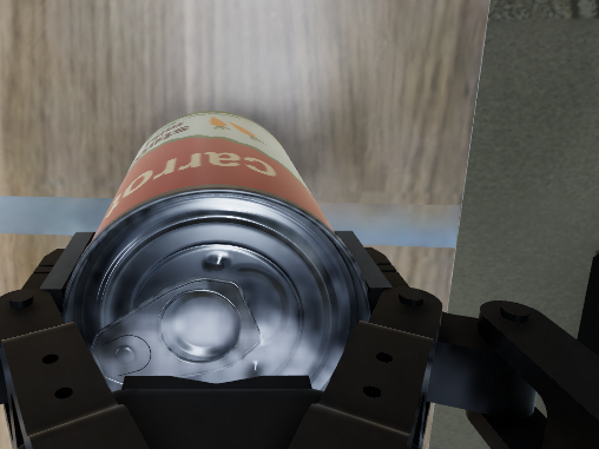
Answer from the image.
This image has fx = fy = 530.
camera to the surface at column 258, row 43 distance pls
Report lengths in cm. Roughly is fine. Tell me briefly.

Estimated at 19 cm.

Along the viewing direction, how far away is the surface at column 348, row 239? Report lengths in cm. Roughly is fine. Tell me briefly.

Depth: 15 cm.

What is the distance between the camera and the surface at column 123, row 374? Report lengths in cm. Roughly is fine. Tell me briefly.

Roughly 12 cm.

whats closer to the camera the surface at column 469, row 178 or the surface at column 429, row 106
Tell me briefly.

Closer: the surface at column 429, row 106

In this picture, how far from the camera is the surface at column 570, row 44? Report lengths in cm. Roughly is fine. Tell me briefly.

Maybe 112 cm.

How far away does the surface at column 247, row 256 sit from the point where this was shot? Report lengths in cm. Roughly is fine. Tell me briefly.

Somewhere near 11 cm.

